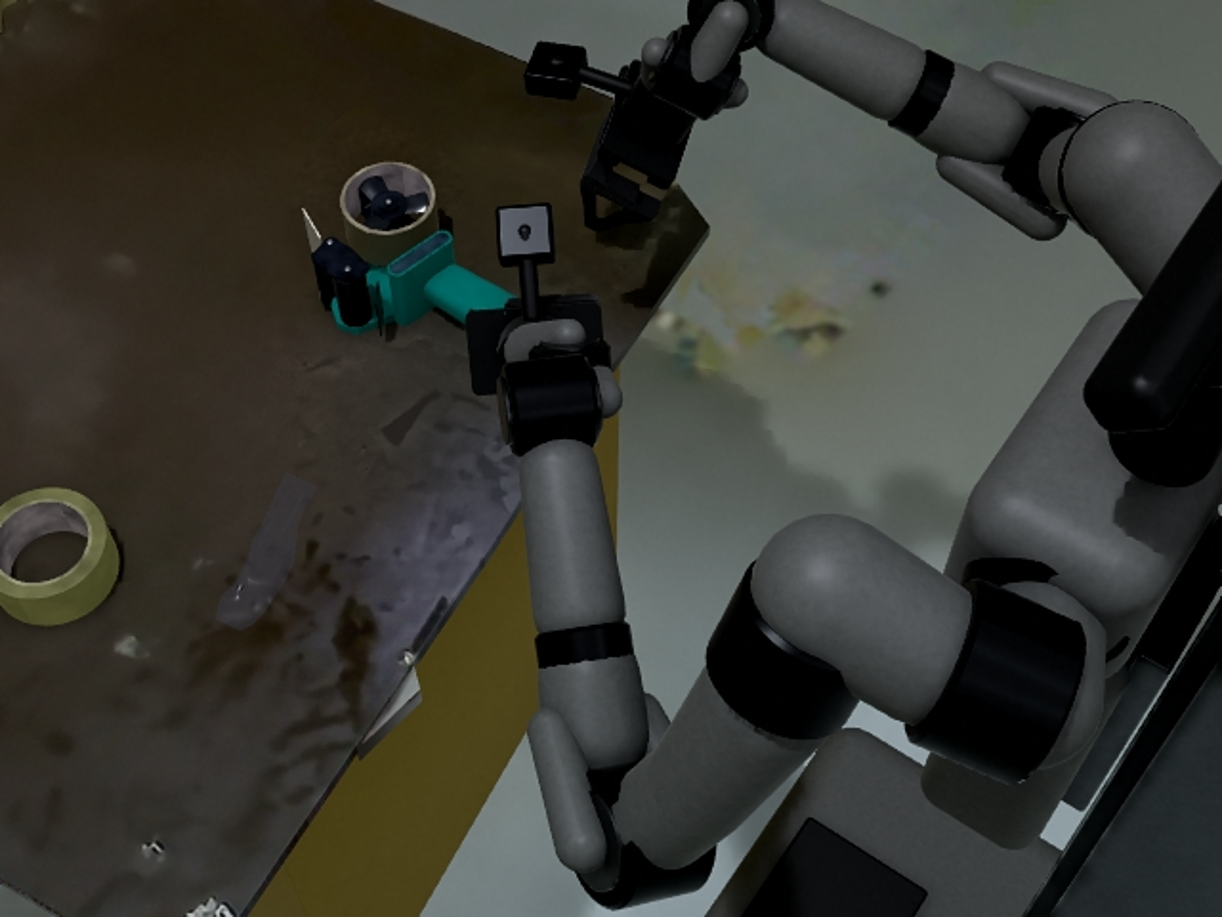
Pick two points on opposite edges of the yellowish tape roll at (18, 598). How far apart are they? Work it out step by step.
Physical size ≈ 11.0 cm
Opposite edges: (59, 489), (59, 624)
Apparent size = 624 - 489 = 135 px
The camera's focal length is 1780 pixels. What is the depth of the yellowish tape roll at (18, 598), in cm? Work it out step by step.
Depth = focal length × physical size / apparent size = 1780 × 11.0 / 135 = 145.0 cm
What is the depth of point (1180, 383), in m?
0.83
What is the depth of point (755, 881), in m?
1.90
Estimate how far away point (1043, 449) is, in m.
0.97
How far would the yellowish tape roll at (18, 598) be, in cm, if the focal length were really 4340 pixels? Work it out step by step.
Depth = focal length × physical size / apparent size = 4340 × 11.0 / 135 = 353.6 cm
